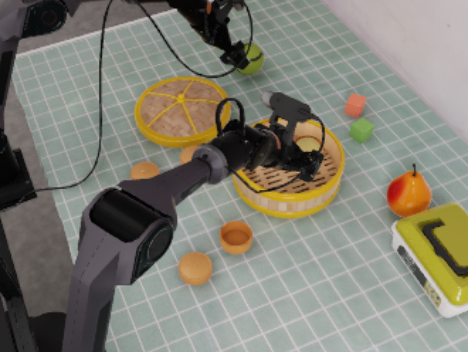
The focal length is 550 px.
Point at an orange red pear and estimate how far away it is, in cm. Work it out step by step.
Pixel: (413, 193)
Endpoints: (388, 206), (426, 182)
Apparent size = sqrt((426 - 388)^2 + (206 - 182)^2) = 45 px
Real size: about 7.9 cm
Distance from the camera = focal length * real size / apparent size = 550 * 7.9 / 45 = 96.6 cm
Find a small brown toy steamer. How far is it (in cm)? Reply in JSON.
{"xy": [230, 234], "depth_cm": 105.0}
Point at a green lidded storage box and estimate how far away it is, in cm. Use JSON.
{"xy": [443, 253], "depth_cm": 90.8}
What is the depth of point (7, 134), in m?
2.347
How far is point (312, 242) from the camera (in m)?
1.034
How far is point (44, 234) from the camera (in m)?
2.019
